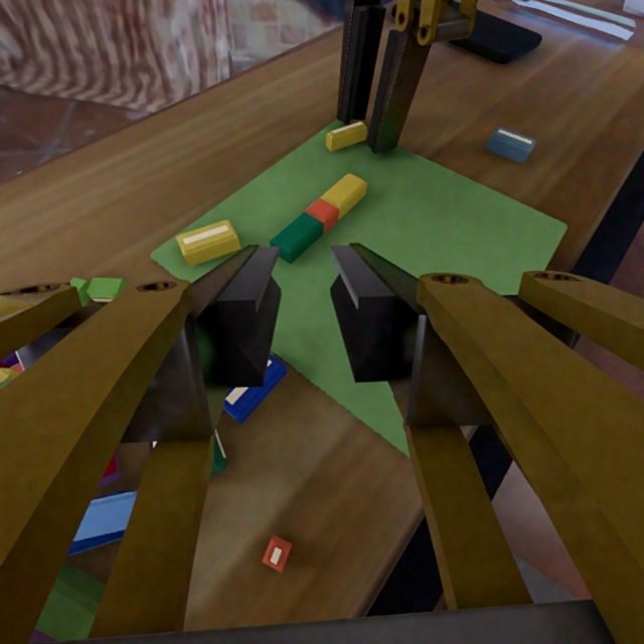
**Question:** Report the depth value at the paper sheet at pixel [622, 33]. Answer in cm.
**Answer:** Roughly 38.8 centimetres.

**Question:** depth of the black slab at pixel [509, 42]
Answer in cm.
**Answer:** Roughly 33.1 centimetres.

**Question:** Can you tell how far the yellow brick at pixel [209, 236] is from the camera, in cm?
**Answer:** Roughly 18.1 centimetres.

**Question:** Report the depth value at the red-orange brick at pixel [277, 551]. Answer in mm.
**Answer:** Roughly 113 millimetres.

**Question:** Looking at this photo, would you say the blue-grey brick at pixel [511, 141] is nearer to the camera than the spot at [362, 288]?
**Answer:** No.

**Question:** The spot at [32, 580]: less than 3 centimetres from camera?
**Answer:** Yes.

